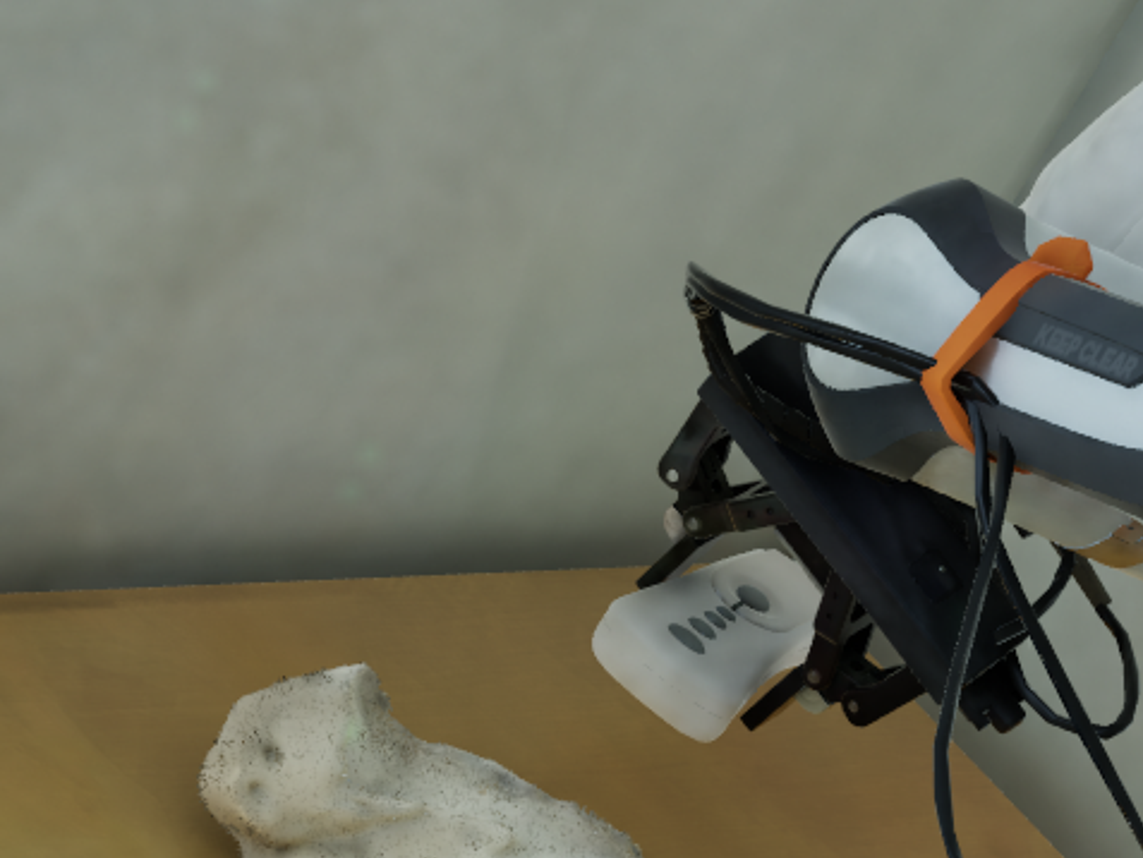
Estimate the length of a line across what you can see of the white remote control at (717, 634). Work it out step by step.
Real size ~ 5.3 cm
Edges: (669, 580), (762, 685)
Size in pixels = sqrt((762 - 669)**2 + (685 - 580)**2) = 140 px
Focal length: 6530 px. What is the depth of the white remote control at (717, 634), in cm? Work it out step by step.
Distance from the camera = focal length * real size / size in pixels = 6530 * 5.3 / 140 = 247.2 cm
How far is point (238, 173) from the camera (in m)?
2.344
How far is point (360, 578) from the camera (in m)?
2.523
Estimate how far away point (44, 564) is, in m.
2.436
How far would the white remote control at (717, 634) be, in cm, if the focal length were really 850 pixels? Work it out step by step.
Distance from the camera = focal length * real size / size in pixels = 850 * 5.3 / 140 = 32.2 cm
